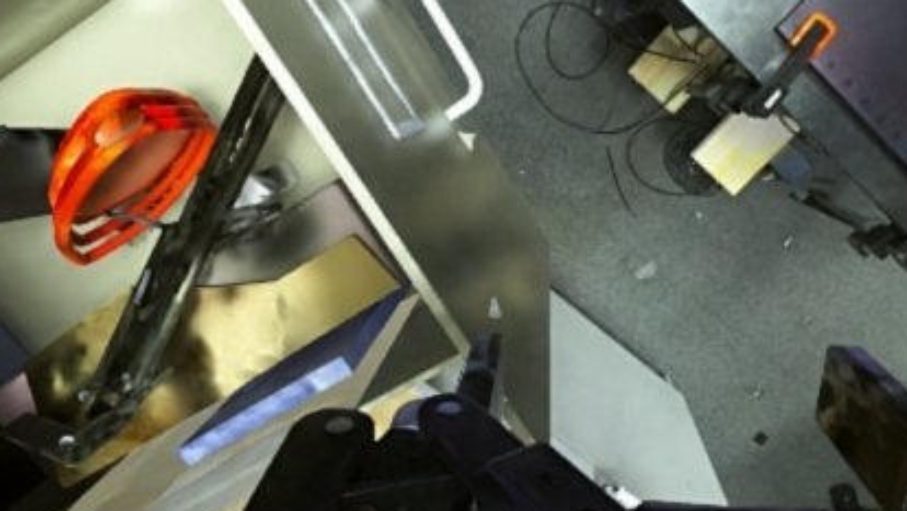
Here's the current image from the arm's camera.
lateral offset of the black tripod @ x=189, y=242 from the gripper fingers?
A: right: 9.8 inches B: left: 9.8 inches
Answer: B: left: 9.8 inches
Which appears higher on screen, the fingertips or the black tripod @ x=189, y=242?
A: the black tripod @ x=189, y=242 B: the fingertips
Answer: A: the black tripod @ x=189, y=242
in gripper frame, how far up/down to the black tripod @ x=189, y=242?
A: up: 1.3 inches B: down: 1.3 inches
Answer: B: down: 1.3 inches
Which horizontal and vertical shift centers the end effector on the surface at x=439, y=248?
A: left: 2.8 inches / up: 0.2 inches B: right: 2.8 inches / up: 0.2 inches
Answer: A: left: 2.8 inches / up: 0.2 inches
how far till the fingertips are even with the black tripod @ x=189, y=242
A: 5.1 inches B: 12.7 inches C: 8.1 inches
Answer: C: 8.1 inches
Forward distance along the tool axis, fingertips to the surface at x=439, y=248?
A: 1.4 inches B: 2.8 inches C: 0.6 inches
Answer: B: 2.8 inches
